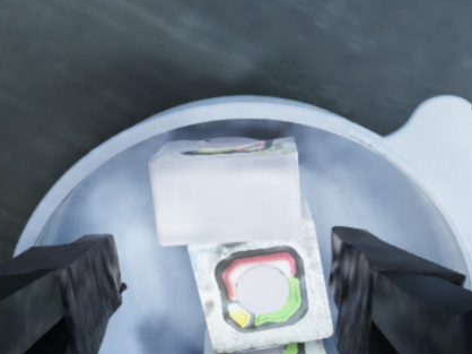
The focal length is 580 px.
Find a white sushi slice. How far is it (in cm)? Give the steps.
Location: (234, 204)
Edges: (152, 194), (299, 185)
Apparent span = √((299 - 152)² + (194 - 185)²) = 147 px
Real span ≈ 3.6 cm
Depth = focal length · real span / apparent span = 580 · 3.6 / 147 = 14.2 cm
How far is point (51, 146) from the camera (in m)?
0.182
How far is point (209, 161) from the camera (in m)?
0.141
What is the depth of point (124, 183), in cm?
17.6
